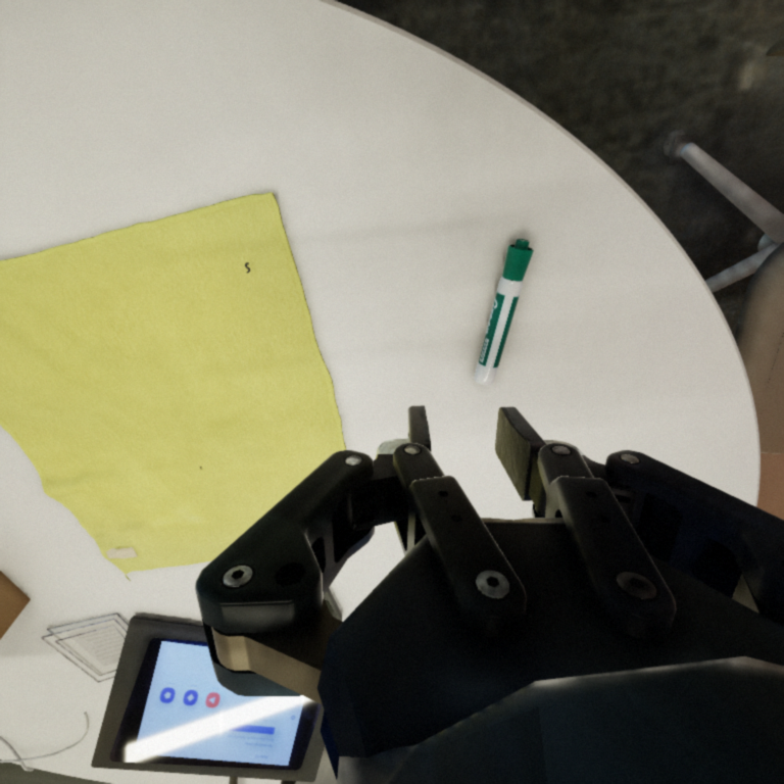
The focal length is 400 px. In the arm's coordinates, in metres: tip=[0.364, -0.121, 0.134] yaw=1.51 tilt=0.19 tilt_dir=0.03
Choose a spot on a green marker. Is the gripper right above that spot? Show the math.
Green marker: pixel (504, 301)
Going straight down, the gripper lands at: (421, 297)
Offset right in the picture ≈ 0.063 m
Offset up in the picture ≈ 0.003 m
Picture right, in the arm's axes = (cos(yaw), sin(yaw)) = (cos(1.51), sin(1.51)) = (0.061, 0.998)
Picture up, in the arm's axes = (-sin(yaw), cos(yaw)) = (-0.998, 0.061)
Move = offset right · picture right + offset up · picture up = 0.063 · (0.061, 0.998) + 0.003 · (-0.998, 0.061) = (0.001, 0.063) m
Target = tip + move = (0.364, -0.121) + (0.001, 0.063) = (0.365, -0.058) m
Length of the move = √(0.001² + 0.063²) = 0.063 m
Lined up (within 0.02 m)? 0.063 ≥ 0.02, so no
